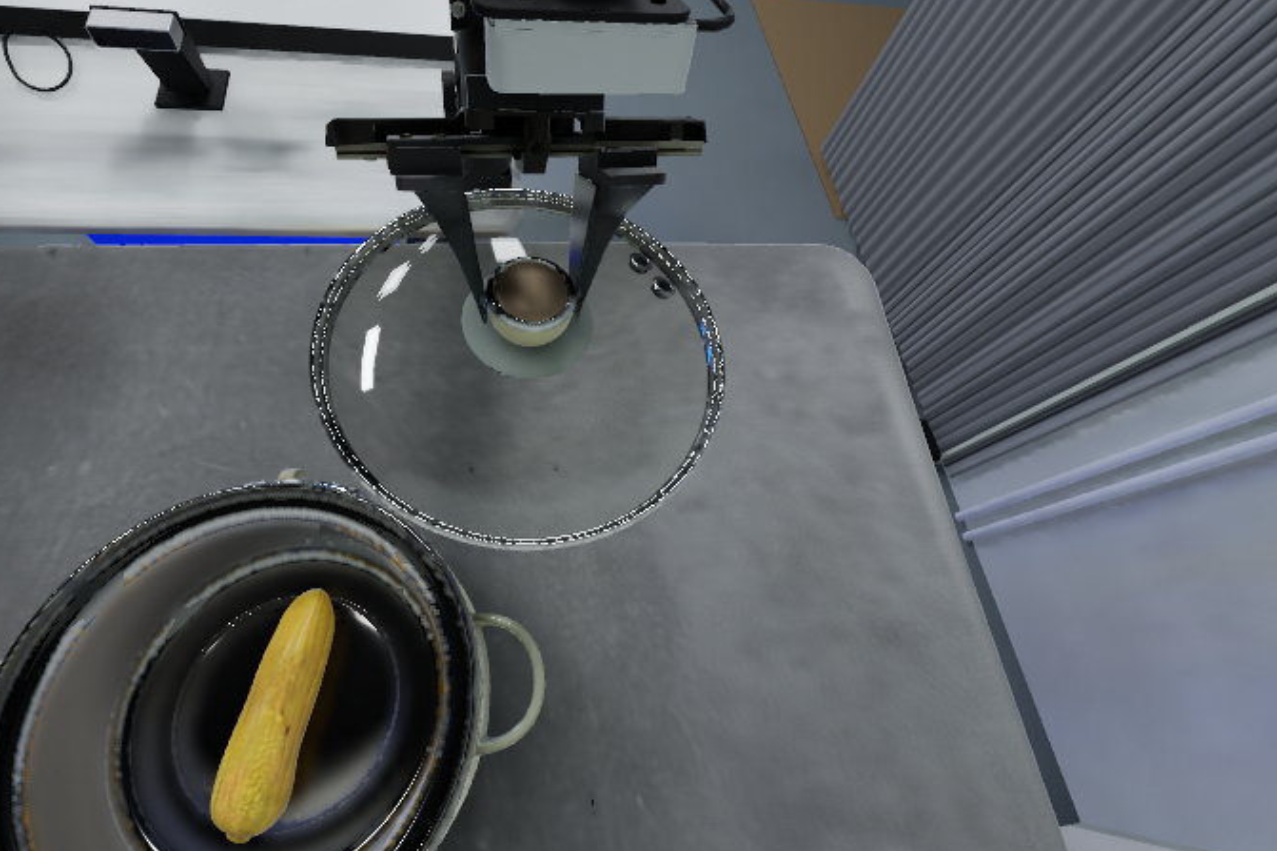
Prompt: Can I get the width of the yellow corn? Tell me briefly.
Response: The physical width of the yellow corn comes out to 1.5 in.

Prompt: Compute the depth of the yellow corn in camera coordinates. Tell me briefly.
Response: Looking through the camera, the yellow corn is about 12.9 in away.

